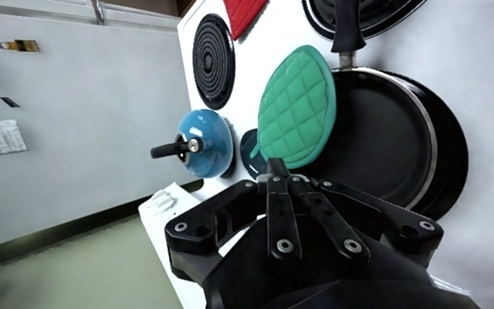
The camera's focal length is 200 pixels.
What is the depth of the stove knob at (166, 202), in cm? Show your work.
Physical span ~ 5.1 cm
Opposite edges: (158, 209), (172, 197)
Span in pixels = sqrt((172 - 158)**2 + (209 - 197)**2) = 18 px
Distance = focal length * physical span / span in pixels = 200 * 5.1 / 18 = 56.7 cm
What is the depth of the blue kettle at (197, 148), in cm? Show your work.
Physical span ~ 17.2 cm
Opposite edges: (178, 128), (222, 174)
Span in pixels = sqrt((222 - 178)**2 + (174 - 128)**2) = 64 px
Distance = focal length * physical span / span in pixels = 200 * 17.2 / 64 = 53.8 cm
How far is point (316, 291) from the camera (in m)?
0.04
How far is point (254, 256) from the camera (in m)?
0.08
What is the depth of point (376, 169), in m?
0.26
